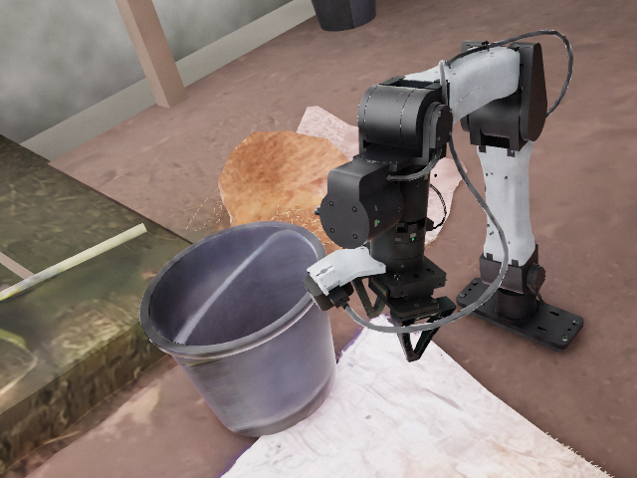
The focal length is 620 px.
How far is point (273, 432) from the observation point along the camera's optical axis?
94.1cm

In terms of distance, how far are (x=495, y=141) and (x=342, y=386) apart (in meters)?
0.453

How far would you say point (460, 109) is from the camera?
642 millimetres

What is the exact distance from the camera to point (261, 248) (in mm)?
1013

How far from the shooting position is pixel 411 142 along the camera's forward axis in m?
0.576

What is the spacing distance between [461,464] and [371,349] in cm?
25.8

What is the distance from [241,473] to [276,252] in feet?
1.120

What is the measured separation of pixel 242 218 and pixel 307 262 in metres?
0.455

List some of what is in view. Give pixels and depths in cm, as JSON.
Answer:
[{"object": "black plant pot", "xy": [227, 301], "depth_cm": 104.8}]

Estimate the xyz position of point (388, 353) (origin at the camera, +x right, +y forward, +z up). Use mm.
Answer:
(117, 1029, -190)

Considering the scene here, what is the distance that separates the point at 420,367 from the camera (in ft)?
3.250

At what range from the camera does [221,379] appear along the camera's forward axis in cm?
84.4

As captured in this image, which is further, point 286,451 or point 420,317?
point 286,451

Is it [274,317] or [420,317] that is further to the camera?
[274,317]

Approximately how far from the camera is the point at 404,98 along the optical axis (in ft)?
1.873

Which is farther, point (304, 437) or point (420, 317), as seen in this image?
point (304, 437)

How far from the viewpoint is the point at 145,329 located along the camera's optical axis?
845 mm

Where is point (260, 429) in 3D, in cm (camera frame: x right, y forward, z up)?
(-8.8, 93.3, -28.8)
